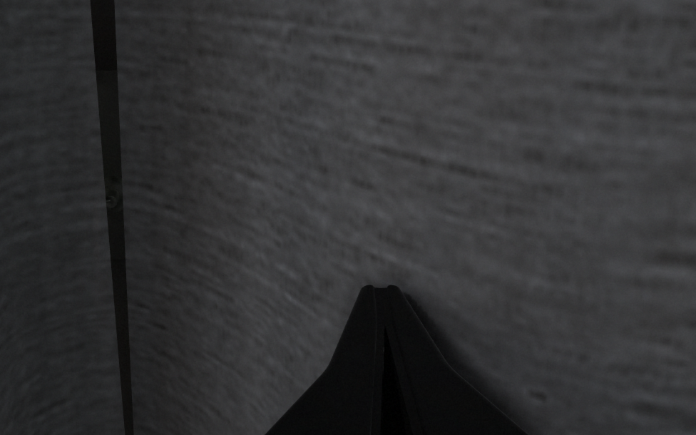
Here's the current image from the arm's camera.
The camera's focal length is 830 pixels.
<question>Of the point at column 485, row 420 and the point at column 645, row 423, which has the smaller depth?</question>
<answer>the point at column 485, row 420</answer>
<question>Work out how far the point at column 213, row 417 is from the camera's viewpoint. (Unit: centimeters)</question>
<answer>about 19.1cm</answer>
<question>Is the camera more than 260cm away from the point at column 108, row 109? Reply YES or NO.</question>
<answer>NO</answer>
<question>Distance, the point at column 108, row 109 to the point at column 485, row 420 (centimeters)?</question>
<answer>about 166.4cm</answer>
